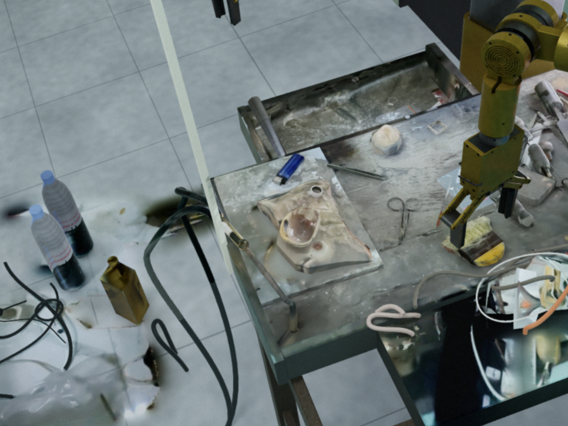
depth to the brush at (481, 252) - 1.35 meters.
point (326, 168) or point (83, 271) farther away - Point (83, 271).
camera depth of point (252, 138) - 1.68 meters.
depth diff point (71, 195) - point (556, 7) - 0.56 meters.
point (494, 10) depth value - 1.63 meters.
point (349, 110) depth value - 1.79 meters.
